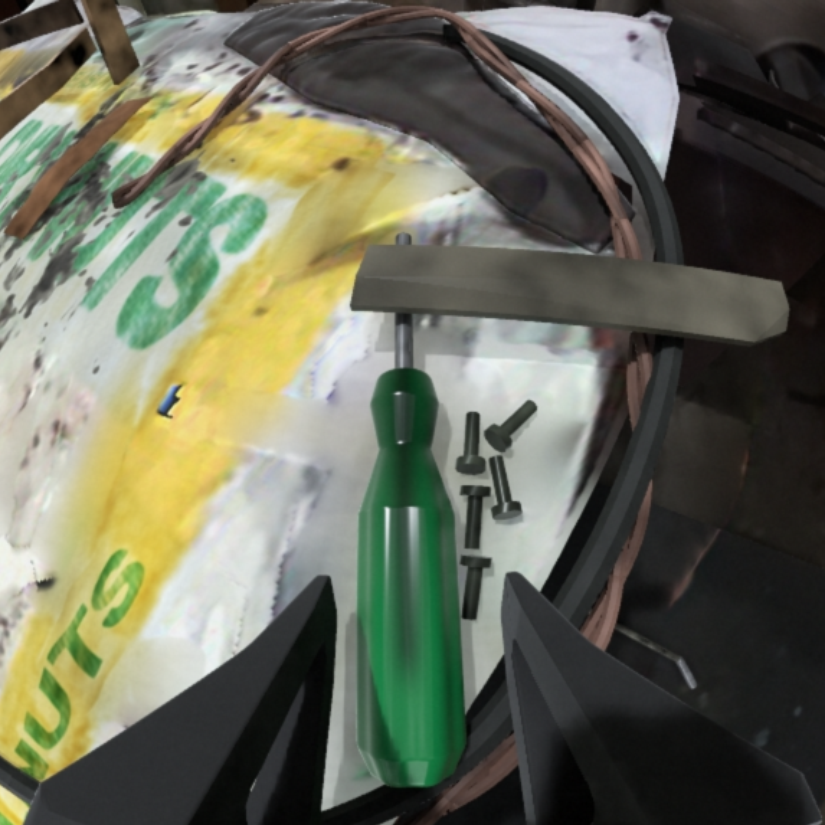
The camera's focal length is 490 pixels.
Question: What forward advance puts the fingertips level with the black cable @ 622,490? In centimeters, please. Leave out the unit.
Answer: 2.2

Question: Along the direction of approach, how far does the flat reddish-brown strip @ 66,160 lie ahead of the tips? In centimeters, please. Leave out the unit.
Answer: 12.8

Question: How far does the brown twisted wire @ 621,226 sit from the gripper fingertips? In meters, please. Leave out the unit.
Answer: 0.127

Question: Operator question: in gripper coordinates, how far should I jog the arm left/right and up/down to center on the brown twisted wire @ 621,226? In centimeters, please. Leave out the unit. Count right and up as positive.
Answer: 6.7, 7.5

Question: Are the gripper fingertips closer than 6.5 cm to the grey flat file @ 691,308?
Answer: no

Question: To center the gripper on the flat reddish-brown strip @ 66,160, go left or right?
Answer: left

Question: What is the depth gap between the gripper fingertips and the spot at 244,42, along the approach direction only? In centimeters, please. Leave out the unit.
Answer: 19.2

